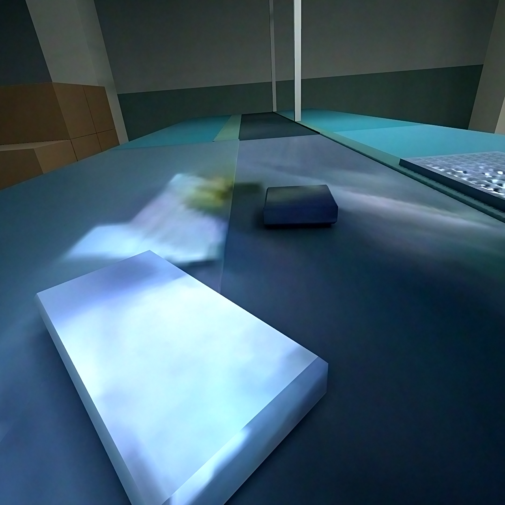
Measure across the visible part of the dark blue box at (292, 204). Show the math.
Real span: about 8.6 cm
Edge pixels: (263, 206), (336, 203)
Span in pixels = sqrt((336 - 263)^2 + (206 - 203)^2) = 73 px
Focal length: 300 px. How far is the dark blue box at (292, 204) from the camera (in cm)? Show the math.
Depth = focal length * real span / span in pixels = 300 * 8.6 / 73 = 35.3 cm
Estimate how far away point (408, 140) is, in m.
0.884
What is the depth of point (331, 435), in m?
0.146
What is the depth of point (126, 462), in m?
0.107
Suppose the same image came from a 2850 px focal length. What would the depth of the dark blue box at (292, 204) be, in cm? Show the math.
Depth = focal length * real span / span in pixels = 2850 * 8.6 / 73 = 335.8 cm
